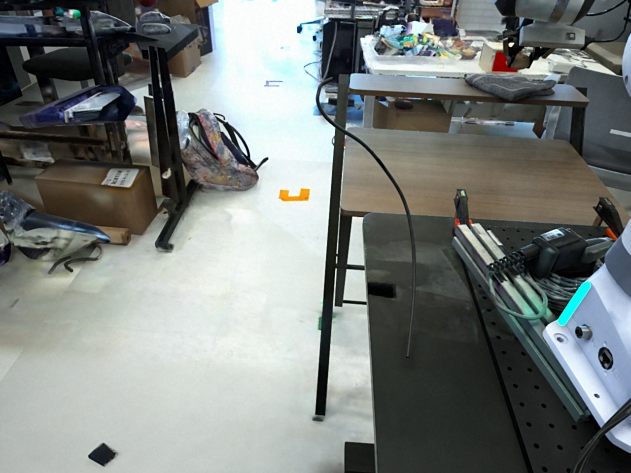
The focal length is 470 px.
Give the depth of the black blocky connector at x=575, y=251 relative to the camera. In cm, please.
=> 67 cm.
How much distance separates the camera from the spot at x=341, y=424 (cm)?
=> 137 cm.
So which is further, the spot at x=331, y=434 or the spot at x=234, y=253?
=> The spot at x=234, y=253.
